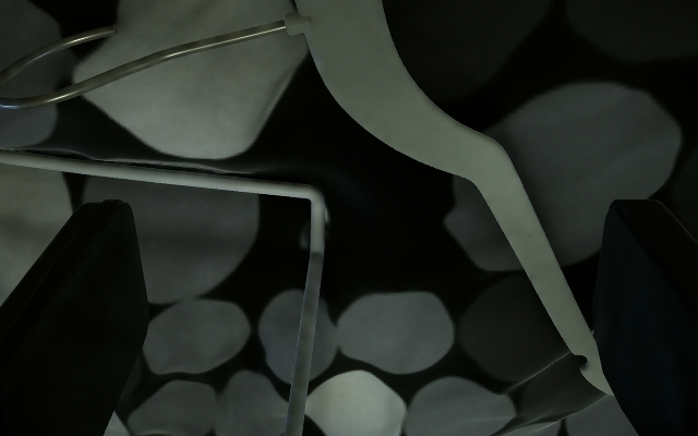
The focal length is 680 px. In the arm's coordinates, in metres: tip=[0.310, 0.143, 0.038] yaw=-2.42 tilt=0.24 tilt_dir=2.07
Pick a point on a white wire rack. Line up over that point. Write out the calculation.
White wire rack: pixel (173, 177)
Where the gripper would land: above the picture
Offset right in the picture ≈ -0.083 m
Offset up in the picture ≈ -0.107 m
Picture right, in the arm's axes = (cos(yaw), sin(yaw)) = (cos(-2.42), sin(-2.42)) = (-0.751, -0.661)
Picture up, in the arm's axes = (-sin(yaw), cos(yaw)) = (0.661, -0.751)
Move = offset right × picture right + offset up × picture up = -0.083 × (-0.751, -0.661) + (-0.107) × (0.661, -0.751) = (-0.008, 0.135) m
Goal = tip + move = (0.310, 0.143) + (-0.008, 0.135) = (0.302, 0.278) m
Distance to move = √((-0.008)² + 0.135²) = 0.135 m
Lined up to begin with (within 0.02 m)? 0.135 ≥ 0.02, so no
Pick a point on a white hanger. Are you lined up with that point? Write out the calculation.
White hanger: pixel (401, 114)
Where the gripper would land: above the picture
Offset right in the picture ≈ 0.007 m
Offset up in the picture ≈ -0.038 m
Picture right, in the arm's axes = (cos(yaw), sin(yaw)) = (cos(-2.42), sin(-2.42)) = (-0.751, -0.661)
Picture up, in the arm's axes = (-sin(yaw), cos(yaw)) = (0.661, -0.751)
Move = offset right × picture right + offset up × picture up = 0.007 × (-0.751, -0.661) + (-0.038) × (0.661, -0.751) = (-0.030, 0.024) m
Goal = tip + move = (0.310, 0.143) + (-0.030, 0.024) = (0.280, 0.167) m
Distance to move = √((-0.030)² + 0.024²) = 0.038 m
Lined up (within 0.02 m)? 0.038 ≥ 0.02, so no
